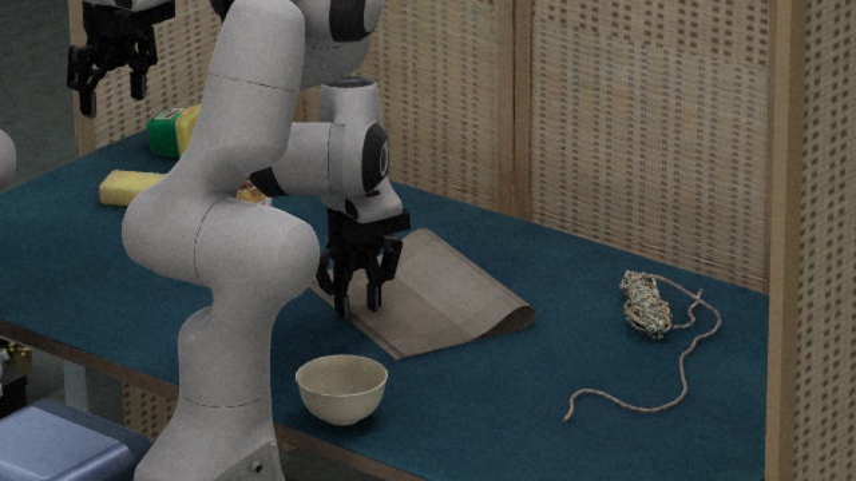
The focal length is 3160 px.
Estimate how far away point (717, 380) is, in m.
4.18
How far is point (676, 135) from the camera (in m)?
4.79
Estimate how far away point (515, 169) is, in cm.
501.0
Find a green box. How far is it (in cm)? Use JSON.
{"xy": [161, 138], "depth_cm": 488.5}
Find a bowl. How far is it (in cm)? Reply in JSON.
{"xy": [337, 401], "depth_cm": 401.8}
